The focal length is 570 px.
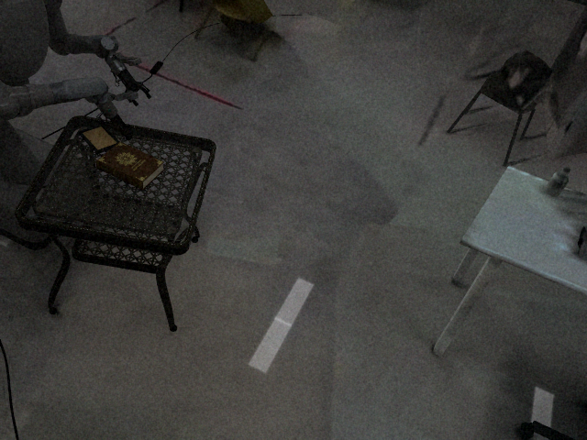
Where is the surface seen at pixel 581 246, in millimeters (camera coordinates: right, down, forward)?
(1137, 103, 2228)

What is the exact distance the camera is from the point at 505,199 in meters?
2.398

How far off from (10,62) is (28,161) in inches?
25.11

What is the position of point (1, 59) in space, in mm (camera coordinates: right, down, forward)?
(-1081, -596, 2091)

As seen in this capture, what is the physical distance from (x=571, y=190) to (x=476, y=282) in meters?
0.655

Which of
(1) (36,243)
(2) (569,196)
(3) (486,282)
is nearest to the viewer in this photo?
(3) (486,282)

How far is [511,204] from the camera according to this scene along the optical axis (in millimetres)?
2379

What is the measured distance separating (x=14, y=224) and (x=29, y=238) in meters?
0.095

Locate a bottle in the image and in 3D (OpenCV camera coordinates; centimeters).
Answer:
[559,176], at (113.2, -18.5, 240.0)

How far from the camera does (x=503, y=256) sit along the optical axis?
2.156 metres

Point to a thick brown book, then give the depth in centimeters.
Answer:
(125, 167), 224.6 centimeters

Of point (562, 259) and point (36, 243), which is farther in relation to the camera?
point (36, 243)

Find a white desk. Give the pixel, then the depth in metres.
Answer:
(527, 236), 2.255 metres

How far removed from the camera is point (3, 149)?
257.4 centimetres

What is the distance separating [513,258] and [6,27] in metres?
2.062

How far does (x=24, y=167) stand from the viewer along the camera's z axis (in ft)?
8.634

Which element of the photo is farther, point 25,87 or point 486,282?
point 486,282

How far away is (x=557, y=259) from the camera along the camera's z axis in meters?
2.191

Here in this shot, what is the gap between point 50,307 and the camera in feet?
8.144

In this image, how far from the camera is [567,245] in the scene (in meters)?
2.260
